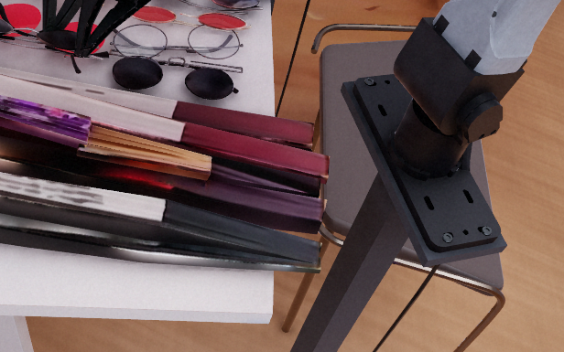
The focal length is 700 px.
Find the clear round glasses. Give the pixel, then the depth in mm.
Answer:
(125, 40), 701 mm

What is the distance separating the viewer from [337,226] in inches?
41.43

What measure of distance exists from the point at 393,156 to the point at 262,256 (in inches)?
6.33

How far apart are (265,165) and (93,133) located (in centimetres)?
15.2

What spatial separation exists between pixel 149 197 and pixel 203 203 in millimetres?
47

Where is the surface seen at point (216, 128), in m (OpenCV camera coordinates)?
(-0.061, -0.044, 0.650)

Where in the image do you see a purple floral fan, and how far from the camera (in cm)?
(197, 165), 58.2 cm

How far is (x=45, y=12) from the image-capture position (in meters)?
0.618

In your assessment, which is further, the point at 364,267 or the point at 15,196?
the point at 364,267

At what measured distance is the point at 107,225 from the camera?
551mm

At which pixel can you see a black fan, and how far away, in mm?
[69, 240], 541 mm

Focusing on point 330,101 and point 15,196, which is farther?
point 330,101

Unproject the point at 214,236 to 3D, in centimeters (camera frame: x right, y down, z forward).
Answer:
(-5.4, 4.9, 56.3)

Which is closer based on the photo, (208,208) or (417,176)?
(208,208)

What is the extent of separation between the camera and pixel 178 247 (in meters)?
0.561

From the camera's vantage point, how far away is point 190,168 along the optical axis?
57.8 centimetres

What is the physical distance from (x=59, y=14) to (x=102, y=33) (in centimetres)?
5.0

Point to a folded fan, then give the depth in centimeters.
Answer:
(109, 211), 54.5 centimeters

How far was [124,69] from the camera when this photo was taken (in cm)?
67.2

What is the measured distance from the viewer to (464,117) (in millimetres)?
545

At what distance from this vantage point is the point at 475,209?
0.632 m
